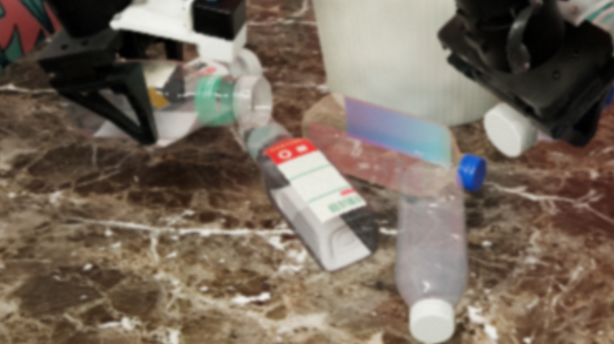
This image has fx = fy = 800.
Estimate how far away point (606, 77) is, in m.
0.504
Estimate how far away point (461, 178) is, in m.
0.706
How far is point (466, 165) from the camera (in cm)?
70.5
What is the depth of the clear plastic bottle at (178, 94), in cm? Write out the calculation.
Real span: about 6.2 cm
Endpoints: (178, 61), (178, 139)
Span in pixels = 139 - 61 = 78 px
Depth = focal length * real span / span in pixels = 800 * 6.2 / 78 = 63.6 cm
